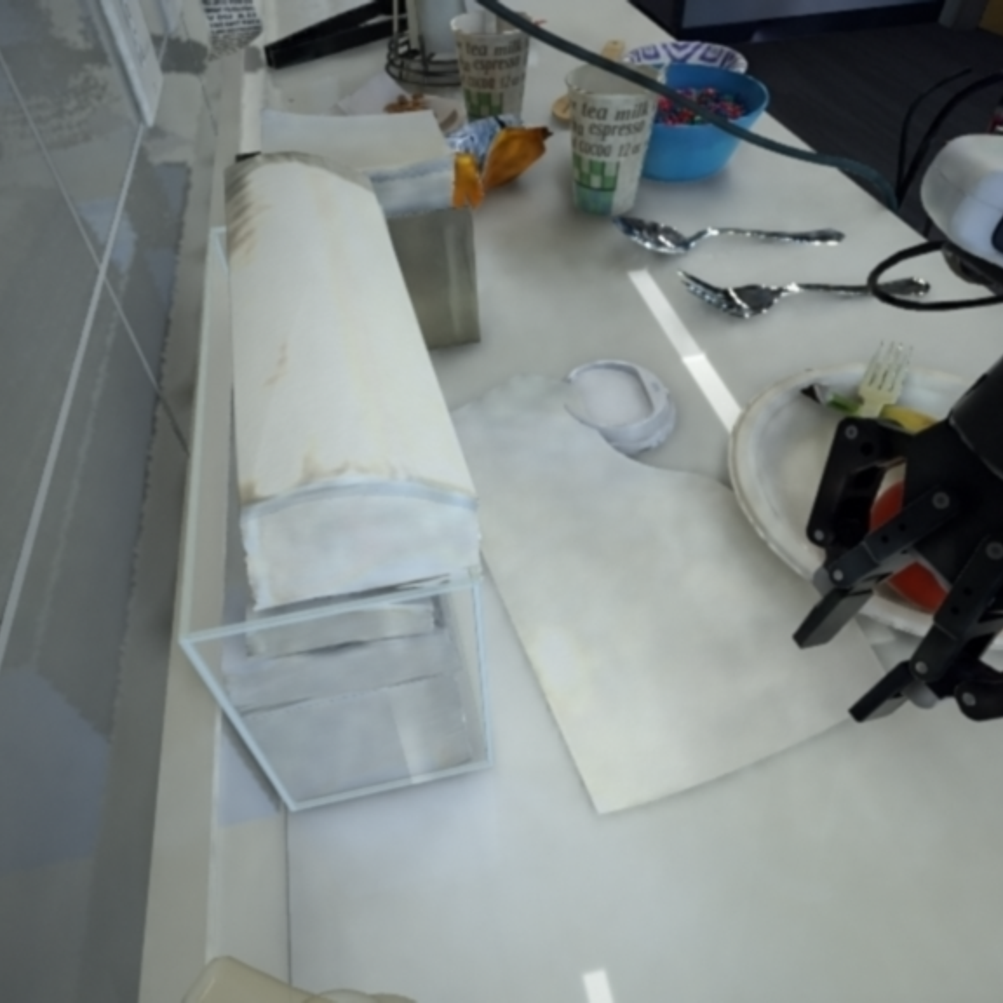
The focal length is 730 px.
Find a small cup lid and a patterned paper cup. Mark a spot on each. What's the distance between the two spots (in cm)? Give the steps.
Small cup lid: at (624, 408), depth ≈ 50.3 cm
Patterned paper cup: at (603, 98), depth ≈ 62.4 cm
Difference in the image plane ≈ 28.1 cm
Depth difference = 62.4 − 50.3 = 12.1 cm
Distance = √(difference in the image plane² + depth difference²) = √(28.1² + 12.1²) = 30.6 cm
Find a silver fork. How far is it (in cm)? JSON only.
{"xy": [742, 305], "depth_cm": 59.9}
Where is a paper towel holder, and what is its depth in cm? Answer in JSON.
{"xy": [349, 737], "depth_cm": 29.9}
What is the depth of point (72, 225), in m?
0.261
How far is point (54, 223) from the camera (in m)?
0.246
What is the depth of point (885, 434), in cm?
30.3
